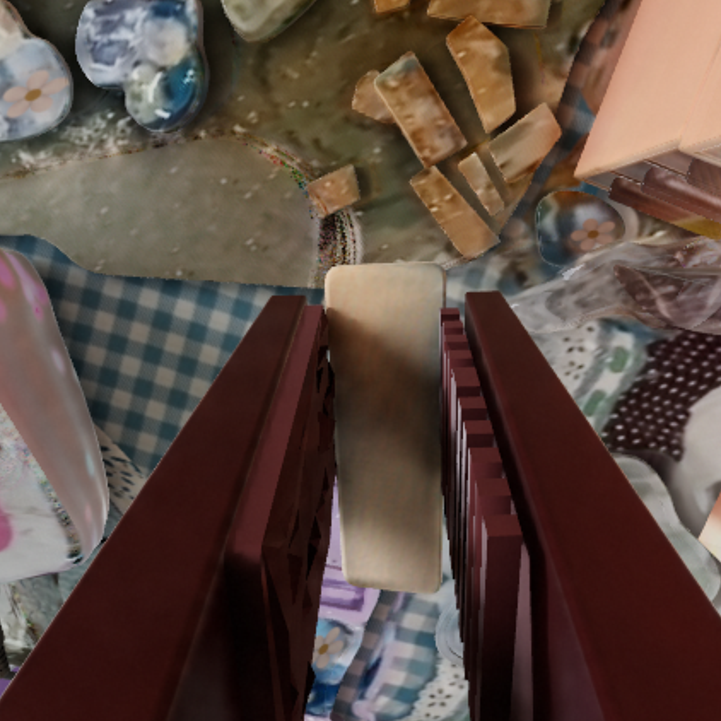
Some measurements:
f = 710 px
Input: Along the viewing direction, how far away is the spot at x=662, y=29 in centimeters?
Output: 23.3
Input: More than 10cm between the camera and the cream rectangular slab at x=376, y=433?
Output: No.
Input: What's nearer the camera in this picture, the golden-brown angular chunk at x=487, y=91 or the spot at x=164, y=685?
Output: spot at x=164, y=685
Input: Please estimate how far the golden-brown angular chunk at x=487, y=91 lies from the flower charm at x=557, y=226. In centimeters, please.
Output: 6.0
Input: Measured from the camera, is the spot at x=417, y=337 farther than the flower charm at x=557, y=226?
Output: No.
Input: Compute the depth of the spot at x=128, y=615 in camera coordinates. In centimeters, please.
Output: 3.3
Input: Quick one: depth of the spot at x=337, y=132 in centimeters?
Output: 29.1
